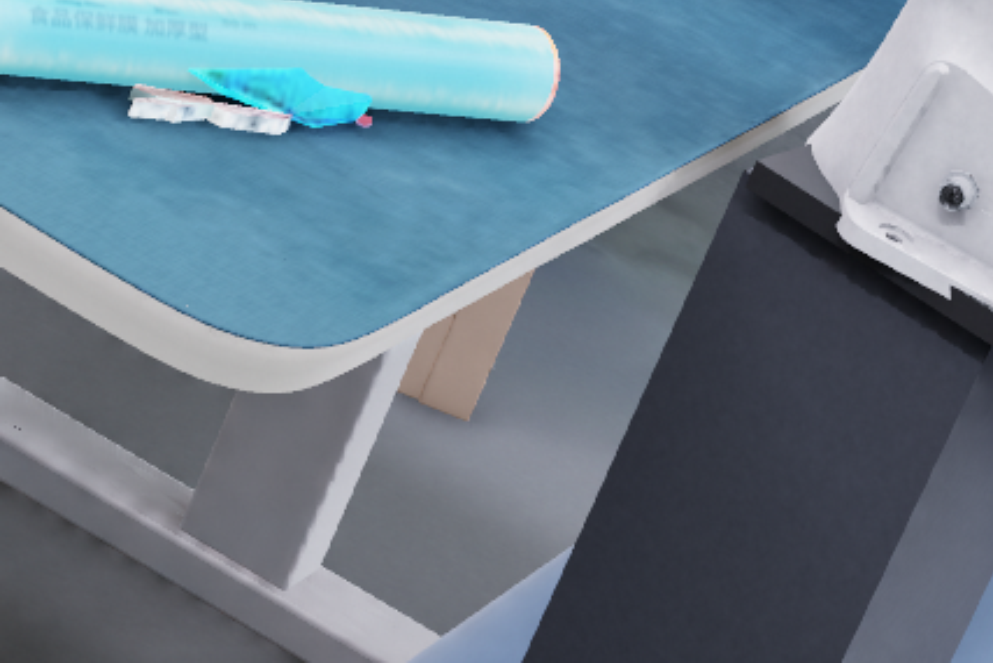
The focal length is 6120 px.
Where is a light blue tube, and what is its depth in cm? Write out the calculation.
Location: (40, 17)
Edges: (268, 132), (282, 0)
Apparent span = sqrt((282 - 268)**2 + (132 - 0)**2) = 133 px
Real span ~ 5.8 cm
Distance = focal length * real span / apparent span = 6120 * 5.8 / 133 = 266.9 cm
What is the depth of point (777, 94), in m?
2.799
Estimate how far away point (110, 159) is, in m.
2.436
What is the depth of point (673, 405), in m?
2.740
